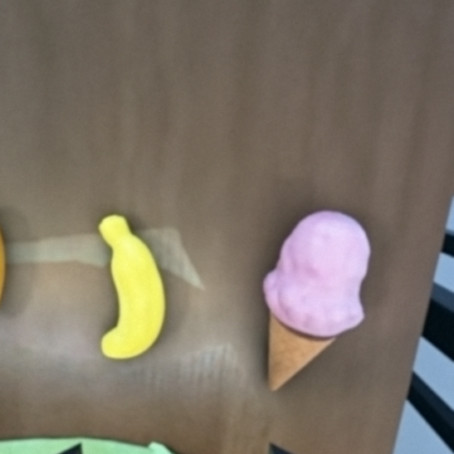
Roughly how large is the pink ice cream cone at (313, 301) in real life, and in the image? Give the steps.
Physical size ≈ 6.9 cm
Opposite edges: (308, 361), (321, 211)
Apparent size = √((321 - 308)² + (361 - 211)²) = 151 px
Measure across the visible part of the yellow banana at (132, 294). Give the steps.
Physical size ≈ 5.9 cm
Opposite edges: (131, 234), (133, 355)
Apparent size = √((133 - 131)² + (355 - 234)²) = 121 px
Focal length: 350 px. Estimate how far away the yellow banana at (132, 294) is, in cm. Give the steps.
Distance = focal length · physical size / apparent size = 350 · 5.9 / 121 = 17.1 cm
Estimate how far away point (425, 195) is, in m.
0.170
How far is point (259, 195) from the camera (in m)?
0.170
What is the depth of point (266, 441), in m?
0.210
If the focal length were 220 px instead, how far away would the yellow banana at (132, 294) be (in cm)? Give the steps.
Distance = focal length · physical size / apparent size = 220 · 5.9 / 121 = 10.7 cm
